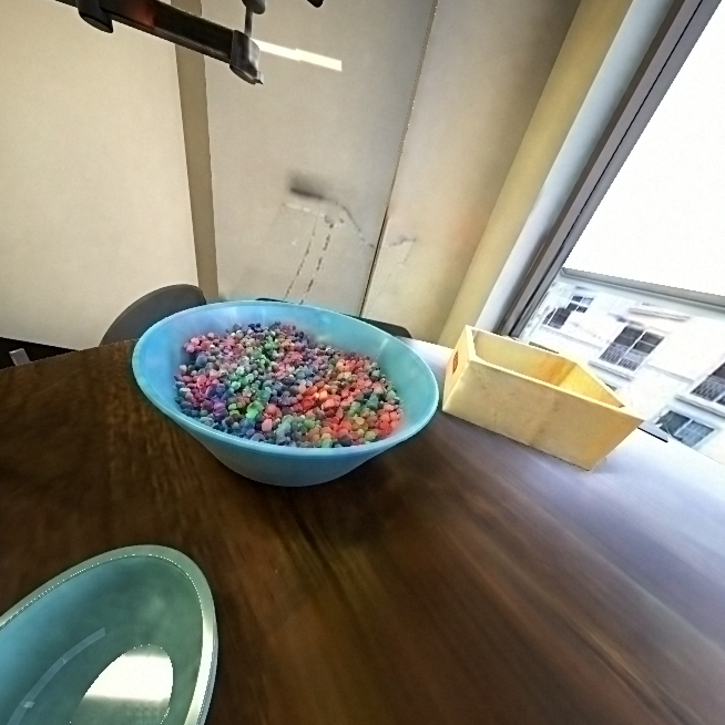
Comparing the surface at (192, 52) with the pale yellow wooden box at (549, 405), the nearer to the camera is the pale yellow wooden box at (549, 405).
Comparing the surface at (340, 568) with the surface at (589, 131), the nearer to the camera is the surface at (340, 568).
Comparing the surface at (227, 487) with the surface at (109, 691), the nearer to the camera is the surface at (109, 691).
